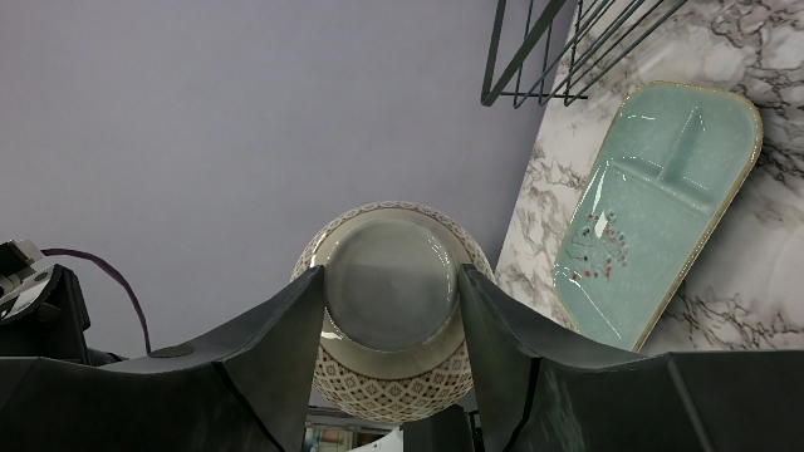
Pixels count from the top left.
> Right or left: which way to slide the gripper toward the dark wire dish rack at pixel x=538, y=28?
right
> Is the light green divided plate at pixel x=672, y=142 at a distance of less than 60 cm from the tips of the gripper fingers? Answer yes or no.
Yes
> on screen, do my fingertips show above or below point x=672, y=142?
Below
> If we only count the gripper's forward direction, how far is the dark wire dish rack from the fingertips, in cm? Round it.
21
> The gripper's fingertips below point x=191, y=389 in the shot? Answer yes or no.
No
